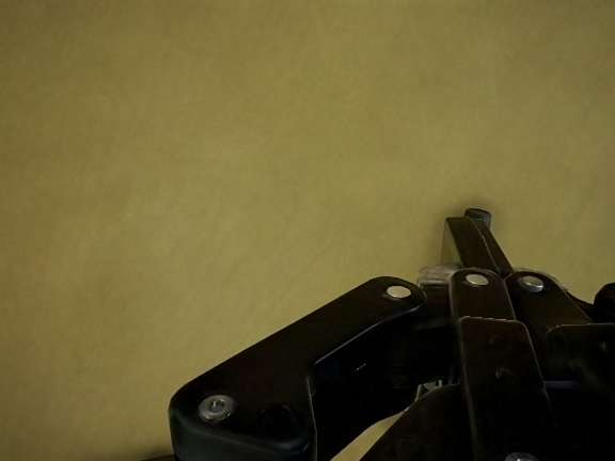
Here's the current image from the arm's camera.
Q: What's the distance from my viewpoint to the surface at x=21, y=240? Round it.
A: 0.29m
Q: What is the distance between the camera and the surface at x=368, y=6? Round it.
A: 0.24m
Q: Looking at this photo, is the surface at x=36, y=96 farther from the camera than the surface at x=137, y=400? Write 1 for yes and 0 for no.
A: 0
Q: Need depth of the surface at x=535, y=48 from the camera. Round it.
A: 0.24m
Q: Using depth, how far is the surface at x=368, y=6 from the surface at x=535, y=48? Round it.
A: 0.08m
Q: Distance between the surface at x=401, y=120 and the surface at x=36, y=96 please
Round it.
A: 0.17m
